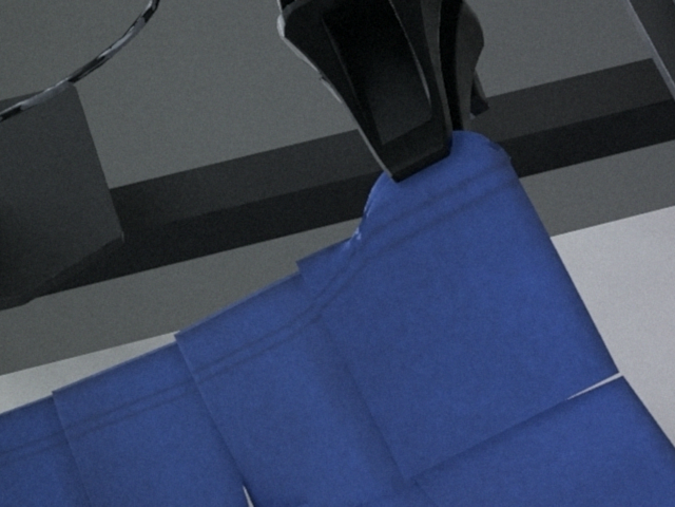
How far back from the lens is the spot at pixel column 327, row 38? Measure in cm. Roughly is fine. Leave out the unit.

82

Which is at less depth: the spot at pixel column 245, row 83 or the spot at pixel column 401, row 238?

spot at pixel column 401, row 238

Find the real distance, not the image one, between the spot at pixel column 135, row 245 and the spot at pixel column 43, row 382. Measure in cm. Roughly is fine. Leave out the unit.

18

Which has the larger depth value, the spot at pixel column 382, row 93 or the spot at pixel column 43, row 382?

spot at pixel column 43, row 382

